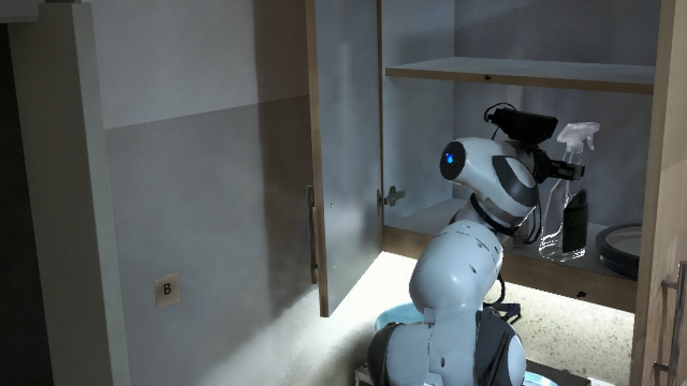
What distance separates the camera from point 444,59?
1.949m

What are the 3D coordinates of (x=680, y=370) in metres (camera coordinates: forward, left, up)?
(1.236, -0.529, -0.279)

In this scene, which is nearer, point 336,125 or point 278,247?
point 336,125

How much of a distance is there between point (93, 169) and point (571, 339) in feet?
4.028

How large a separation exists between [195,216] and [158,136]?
0.184 metres

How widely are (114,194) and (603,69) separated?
103.2 cm

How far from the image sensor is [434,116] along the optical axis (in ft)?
6.513

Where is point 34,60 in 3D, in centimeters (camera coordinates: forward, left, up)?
(137.3, 53.9, 23.2)

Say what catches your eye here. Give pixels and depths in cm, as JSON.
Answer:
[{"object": "black lid", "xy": [609, 264], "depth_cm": 156.8}, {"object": "cabinet door", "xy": [349, 65], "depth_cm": 158.5}, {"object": "clear spray bottle", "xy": [570, 226], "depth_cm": 156.4}]

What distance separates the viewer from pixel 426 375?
1.014 meters

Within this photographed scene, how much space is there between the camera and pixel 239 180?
1.608m

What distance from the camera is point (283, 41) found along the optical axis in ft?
5.386

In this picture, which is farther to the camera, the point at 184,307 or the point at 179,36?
the point at 184,307

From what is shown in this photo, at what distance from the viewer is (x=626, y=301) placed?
5.016ft

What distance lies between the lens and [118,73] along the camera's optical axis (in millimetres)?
1355

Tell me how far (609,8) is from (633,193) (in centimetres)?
41.9

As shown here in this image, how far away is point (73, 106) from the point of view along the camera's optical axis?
132.2cm

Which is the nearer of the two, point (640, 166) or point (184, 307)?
point (184, 307)
